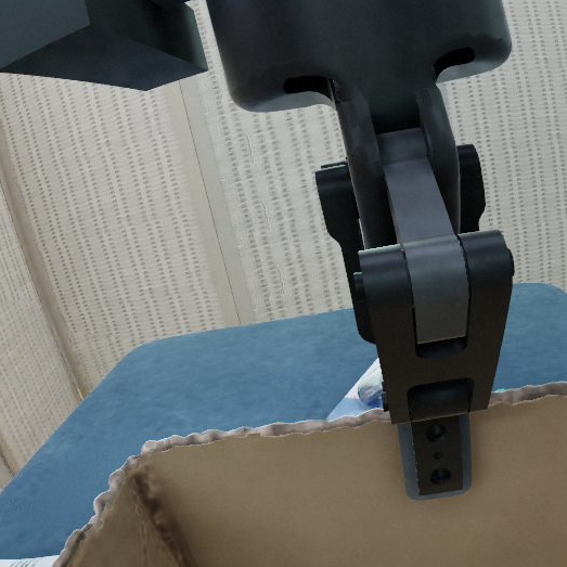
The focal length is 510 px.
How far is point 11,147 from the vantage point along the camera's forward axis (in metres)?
1.18

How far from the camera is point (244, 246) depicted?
3.789 ft

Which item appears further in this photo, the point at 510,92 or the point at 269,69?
the point at 510,92

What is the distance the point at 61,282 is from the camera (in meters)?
1.28

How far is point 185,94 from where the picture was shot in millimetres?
1063

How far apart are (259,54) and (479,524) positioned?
16.3cm

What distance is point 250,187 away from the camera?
3.686ft

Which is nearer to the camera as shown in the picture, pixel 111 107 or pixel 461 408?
pixel 461 408

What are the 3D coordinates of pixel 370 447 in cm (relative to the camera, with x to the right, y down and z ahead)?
(2.8, 5.2, 15.8)

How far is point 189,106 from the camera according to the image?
107.0 cm

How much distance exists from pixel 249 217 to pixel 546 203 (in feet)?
2.35

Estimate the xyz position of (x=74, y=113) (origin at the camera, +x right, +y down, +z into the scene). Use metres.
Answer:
(-0.496, -0.421, 1.124)

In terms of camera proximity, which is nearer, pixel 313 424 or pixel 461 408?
pixel 461 408

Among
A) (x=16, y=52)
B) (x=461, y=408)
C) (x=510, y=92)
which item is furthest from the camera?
(x=510, y=92)

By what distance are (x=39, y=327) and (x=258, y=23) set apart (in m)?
1.30

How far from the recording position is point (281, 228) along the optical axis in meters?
1.15

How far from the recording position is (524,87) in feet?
3.50

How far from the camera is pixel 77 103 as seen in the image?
1114 mm

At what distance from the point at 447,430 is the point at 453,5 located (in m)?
0.11

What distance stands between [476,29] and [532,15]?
123.1cm

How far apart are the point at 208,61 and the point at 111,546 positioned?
42.54 inches

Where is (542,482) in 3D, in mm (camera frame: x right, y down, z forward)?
(90, 66, 151)

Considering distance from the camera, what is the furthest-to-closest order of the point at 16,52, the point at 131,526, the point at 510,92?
the point at 510,92 > the point at 131,526 > the point at 16,52
